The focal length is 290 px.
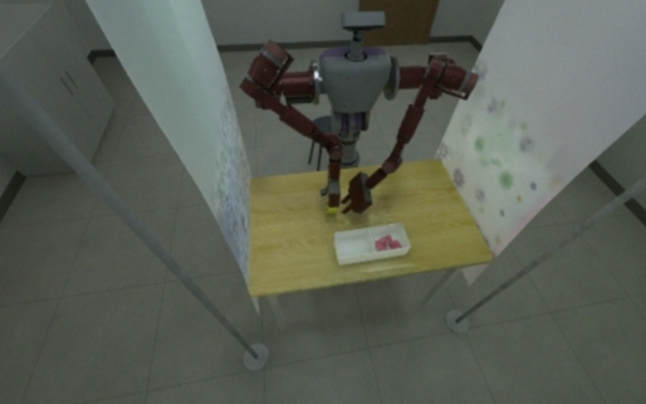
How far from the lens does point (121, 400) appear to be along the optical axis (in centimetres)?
152.6

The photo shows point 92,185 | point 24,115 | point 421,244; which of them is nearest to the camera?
point 24,115

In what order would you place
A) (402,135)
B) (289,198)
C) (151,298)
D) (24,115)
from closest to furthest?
(24,115)
(402,135)
(289,198)
(151,298)

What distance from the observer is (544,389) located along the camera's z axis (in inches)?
61.07

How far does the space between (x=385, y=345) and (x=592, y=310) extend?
1.391 metres

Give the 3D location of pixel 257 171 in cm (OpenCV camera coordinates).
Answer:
(-55.5, -25.6, 250.7)

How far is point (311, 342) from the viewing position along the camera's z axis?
66.69 inches

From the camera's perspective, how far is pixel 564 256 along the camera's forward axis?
2.049 m

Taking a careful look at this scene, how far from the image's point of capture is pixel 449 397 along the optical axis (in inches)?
60.29

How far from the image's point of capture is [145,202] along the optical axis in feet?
7.542

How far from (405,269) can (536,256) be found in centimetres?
148.4

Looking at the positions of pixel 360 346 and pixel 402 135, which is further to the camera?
pixel 360 346

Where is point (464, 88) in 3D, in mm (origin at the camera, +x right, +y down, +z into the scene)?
(458, -366, 934)

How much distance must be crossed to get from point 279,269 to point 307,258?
120 millimetres

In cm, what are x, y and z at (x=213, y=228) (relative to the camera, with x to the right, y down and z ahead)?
(-79.7, 19.2, 216.1)

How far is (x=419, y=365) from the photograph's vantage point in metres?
1.623

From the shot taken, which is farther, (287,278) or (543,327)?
(543,327)

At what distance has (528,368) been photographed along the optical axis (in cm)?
161.4

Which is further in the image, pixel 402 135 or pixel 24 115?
pixel 402 135

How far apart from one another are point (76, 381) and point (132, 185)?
4.488 feet

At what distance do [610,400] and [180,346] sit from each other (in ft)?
7.845

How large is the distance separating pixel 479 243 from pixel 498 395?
94.4 centimetres

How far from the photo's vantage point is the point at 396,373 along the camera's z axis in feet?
5.249
